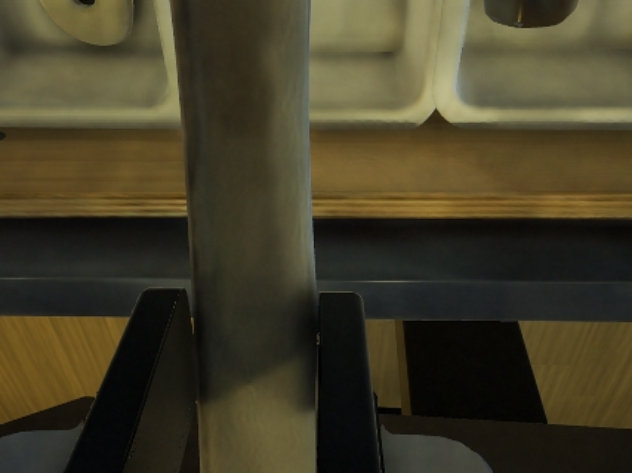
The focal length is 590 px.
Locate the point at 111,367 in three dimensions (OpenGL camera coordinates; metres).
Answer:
(-0.025, -0.016, -0.073)

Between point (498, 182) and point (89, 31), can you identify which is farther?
point (89, 31)

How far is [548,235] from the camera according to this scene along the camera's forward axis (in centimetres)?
19.6

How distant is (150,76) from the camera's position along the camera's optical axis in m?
0.240

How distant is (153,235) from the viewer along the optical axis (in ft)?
0.658

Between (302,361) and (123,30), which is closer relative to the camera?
(302,361)

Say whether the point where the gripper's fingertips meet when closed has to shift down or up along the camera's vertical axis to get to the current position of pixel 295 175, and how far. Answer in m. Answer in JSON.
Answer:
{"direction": "up", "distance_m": 0.024}

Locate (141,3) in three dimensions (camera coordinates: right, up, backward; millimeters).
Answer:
(-71, 95, -240)

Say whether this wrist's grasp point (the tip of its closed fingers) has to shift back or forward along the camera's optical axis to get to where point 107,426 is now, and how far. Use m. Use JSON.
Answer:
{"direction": "back", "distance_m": 0.030}

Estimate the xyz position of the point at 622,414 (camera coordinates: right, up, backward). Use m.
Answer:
(0.891, -0.519, -1.714)

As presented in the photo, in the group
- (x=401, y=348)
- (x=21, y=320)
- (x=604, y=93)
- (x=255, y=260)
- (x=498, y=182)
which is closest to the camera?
(x=255, y=260)

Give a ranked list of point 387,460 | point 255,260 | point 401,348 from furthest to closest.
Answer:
point 401,348, point 255,260, point 387,460

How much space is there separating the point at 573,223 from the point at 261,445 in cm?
14.5

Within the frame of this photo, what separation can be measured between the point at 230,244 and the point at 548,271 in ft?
0.427

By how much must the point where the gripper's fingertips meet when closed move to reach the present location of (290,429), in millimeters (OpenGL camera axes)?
(5, -16, -2)

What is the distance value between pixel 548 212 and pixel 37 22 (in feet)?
0.709

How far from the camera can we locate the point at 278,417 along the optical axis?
0.316 feet

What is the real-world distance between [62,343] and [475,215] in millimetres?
1598

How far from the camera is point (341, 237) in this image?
19.8cm

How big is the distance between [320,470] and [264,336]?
3.3 centimetres

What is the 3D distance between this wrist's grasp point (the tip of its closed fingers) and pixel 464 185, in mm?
123

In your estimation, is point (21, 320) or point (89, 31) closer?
point (89, 31)

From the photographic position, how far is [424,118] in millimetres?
221

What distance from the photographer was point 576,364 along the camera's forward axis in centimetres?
157.2

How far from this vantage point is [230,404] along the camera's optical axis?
0.314 feet

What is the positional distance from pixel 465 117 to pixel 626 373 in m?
1.632

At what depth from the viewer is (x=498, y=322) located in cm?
42.3
